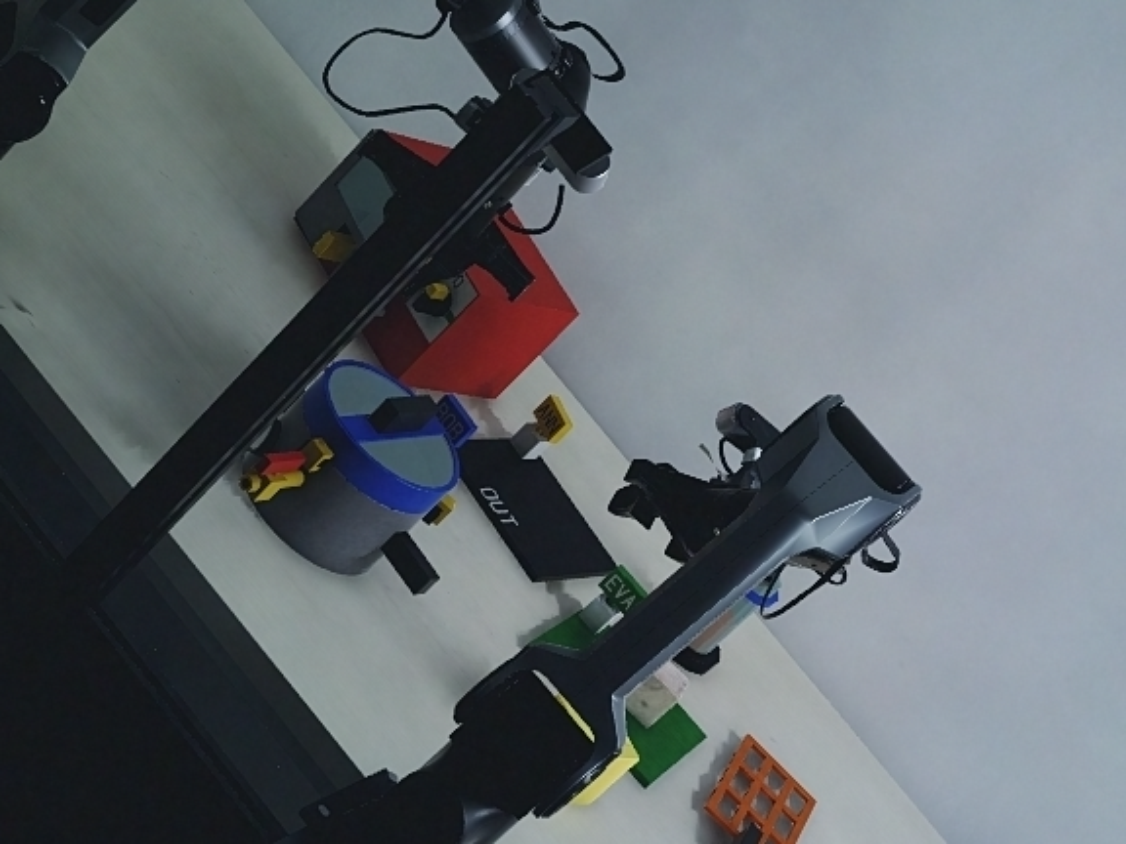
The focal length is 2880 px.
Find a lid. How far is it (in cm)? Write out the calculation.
Location: (364, 413)
Endpoints: (303, 400), (459, 473)
Apparent span = √((459 - 303)² + (473 - 400)²) = 172 px
Actual span ≈ 13.5 cm
Distance from the camera = focal length × actual span / apparent span = 2880 × 13.5 / 172 = 226.0 cm
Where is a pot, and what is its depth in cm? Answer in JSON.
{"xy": [274, 477], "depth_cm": 211.6}
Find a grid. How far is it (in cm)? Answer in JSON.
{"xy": [745, 837], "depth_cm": 231.6}
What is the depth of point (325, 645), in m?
2.125
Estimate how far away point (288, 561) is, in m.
2.166
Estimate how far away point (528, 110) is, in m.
1.785
